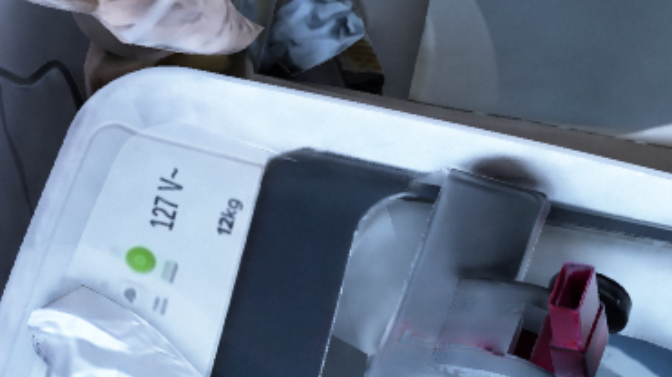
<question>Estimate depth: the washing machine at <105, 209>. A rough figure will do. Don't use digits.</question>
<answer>Seven feet</answer>
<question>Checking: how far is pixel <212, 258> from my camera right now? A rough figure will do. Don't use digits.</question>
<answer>Seven feet</answer>
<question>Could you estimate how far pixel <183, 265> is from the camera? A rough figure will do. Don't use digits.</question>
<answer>Seven feet</answer>
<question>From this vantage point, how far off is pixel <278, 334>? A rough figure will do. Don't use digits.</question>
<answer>Seven feet</answer>
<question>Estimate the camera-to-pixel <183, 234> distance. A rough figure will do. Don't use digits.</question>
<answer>Seven feet</answer>
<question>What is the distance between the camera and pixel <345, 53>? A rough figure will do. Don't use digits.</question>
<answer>Seven feet</answer>
